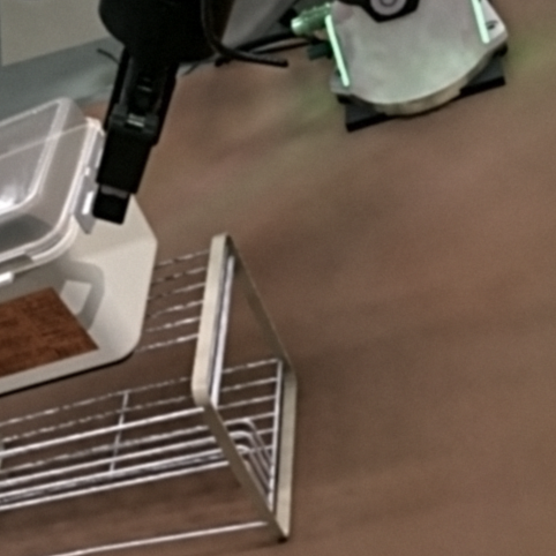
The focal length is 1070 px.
- Going by depth from the camera, is the spot at pixel (299, 152) the nearer one relative to the spot at pixel (196, 442)? (Y/N)
- N
- Looking at this photo, what's the depth of the spot at pixel (549, 323)?
- 87.2cm
- Let me know the depth of the spot at pixel (550, 307).
- 88.5cm
- depth of the spot at pixel (155, 525)
- 85.6cm
- Depth estimate for the spot at pixel (323, 39), please.
- 131.8cm
- Where along the depth axis is the spot at pixel (504, 313), counting from the camera?
- 89.9cm
- Kindly provide the distance between the spot at pixel (299, 152) and the spot at pixel (549, 323).
- 40.9cm
